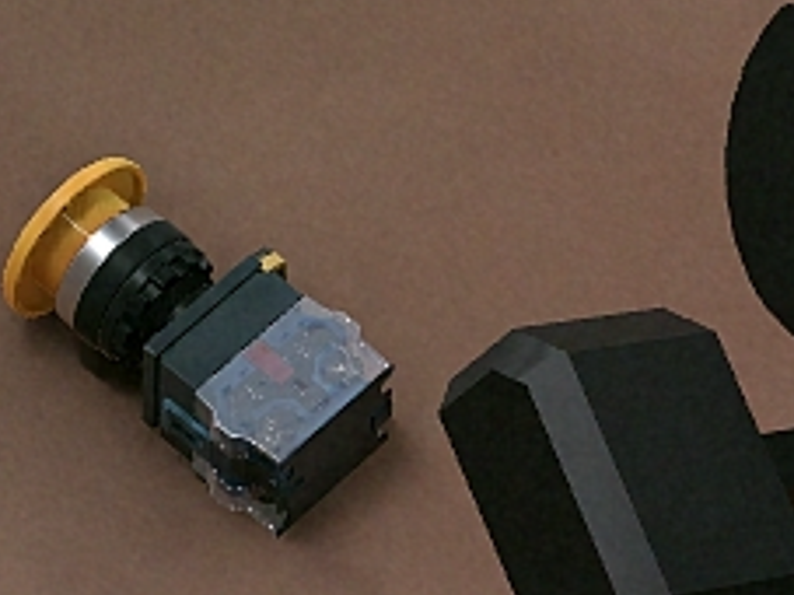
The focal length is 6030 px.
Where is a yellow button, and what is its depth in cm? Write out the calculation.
Location: (138, 278)
Edge pixels: (52, 192), (352, 472)
Span in pixels = √((352 - 52)² + (472 - 192)²) = 410 px
Actual span ≈ 8.3 cm
Depth = focal length · actual span / span in pixels = 6030 · 8.3 / 410 = 122.1 cm
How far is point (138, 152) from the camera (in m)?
1.274
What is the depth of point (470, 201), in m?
1.271
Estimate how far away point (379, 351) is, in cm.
124.9
